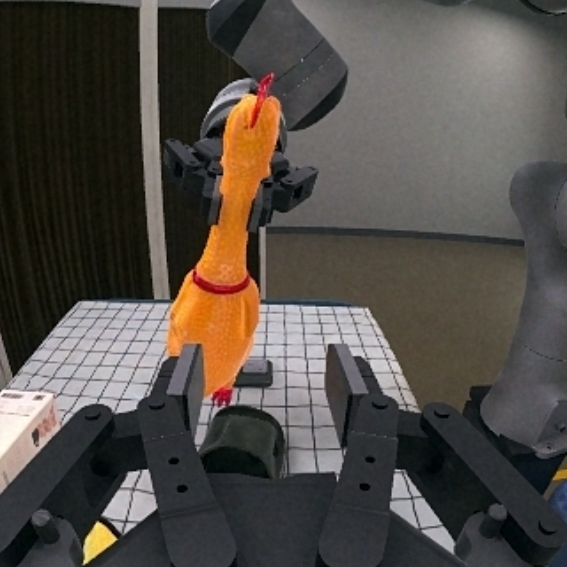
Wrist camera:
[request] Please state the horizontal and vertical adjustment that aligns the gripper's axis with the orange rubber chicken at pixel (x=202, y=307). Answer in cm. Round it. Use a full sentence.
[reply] To line the gripper up with the orange rubber chicken at pixel (x=202, y=307) in its own frame, it should move 4 centimeters to the left and 3 centimeters down.
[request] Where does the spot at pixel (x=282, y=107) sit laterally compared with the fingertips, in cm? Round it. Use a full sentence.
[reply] The lateral offset of the spot at pixel (x=282, y=107) from the gripper fingertips is 3 centimeters to the right.
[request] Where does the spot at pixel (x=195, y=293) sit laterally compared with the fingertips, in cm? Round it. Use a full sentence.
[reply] The lateral offset of the spot at pixel (x=195, y=293) from the gripper fingertips is 5 centimeters to the left.
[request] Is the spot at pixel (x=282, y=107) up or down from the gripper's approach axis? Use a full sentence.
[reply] For pointing at the spot at pixel (x=282, y=107), the required vertical shift in the gripper's frame is up.
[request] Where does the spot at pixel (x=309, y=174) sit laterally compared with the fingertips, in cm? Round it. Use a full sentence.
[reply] The lateral offset of the spot at pixel (x=309, y=174) from the gripper fingertips is 4 centimeters to the right.
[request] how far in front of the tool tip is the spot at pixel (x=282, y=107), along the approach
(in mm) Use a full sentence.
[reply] Moving straight along its axis, the tool tip reaches the level of the spot at pixel (x=282, y=107) after 346 millimeters.
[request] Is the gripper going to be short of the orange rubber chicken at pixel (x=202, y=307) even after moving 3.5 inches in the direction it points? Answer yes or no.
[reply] yes
